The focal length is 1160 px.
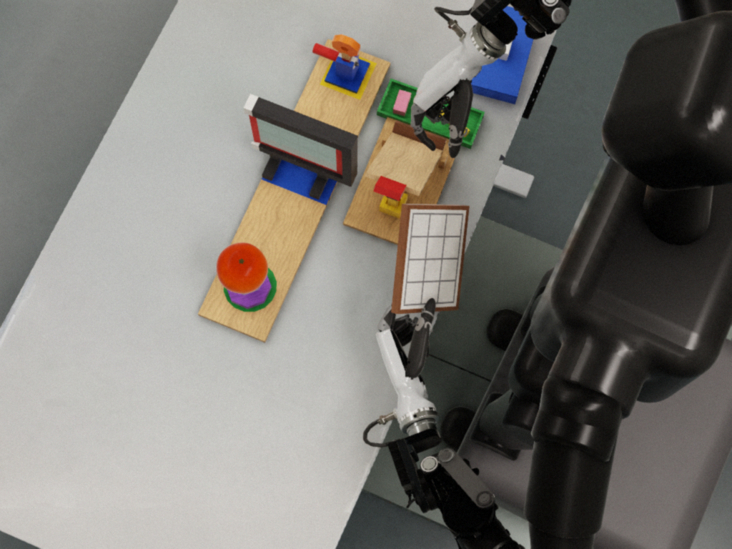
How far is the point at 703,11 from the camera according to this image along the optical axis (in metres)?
1.407

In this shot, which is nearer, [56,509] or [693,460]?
[56,509]

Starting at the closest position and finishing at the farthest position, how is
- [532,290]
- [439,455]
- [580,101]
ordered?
1. [439,455]
2. [532,290]
3. [580,101]

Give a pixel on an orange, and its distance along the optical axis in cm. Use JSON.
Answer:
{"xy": [236, 270], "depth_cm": 162.8}

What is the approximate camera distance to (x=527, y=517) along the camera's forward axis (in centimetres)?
132.1

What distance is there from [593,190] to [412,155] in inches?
17.13

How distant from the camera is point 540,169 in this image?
2.559m

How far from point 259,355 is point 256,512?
232 millimetres

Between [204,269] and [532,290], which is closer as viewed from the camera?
[204,269]

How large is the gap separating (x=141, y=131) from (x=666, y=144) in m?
1.008

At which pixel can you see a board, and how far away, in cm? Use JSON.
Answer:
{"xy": [439, 269], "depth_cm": 161.6}

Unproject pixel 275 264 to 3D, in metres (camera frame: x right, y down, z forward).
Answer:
(-0.138, -0.016, 1.766)

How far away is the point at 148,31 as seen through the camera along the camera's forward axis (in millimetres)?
2647

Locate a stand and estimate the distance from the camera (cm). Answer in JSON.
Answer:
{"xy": [340, 67], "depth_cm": 181.7}

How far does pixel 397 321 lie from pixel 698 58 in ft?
2.280

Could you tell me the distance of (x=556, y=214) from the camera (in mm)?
2530

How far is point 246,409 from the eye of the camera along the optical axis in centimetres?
171.1

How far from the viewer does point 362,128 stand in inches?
72.56

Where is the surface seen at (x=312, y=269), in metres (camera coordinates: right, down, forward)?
(-0.082, -0.007, 1.775)

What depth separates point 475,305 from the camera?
242.8cm
